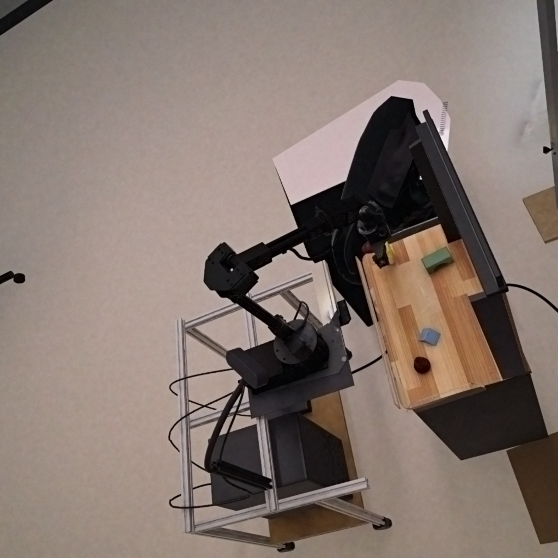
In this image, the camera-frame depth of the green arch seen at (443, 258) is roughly 3.9 feet.
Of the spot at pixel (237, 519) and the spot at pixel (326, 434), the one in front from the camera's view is the spot at pixel (237, 519).
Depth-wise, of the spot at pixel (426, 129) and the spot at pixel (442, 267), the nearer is the spot at pixel (426, 129).
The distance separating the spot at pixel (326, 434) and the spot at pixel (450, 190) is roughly 2.6 feet.
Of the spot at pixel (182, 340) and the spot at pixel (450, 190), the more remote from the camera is the spot at pixel (182, 340).
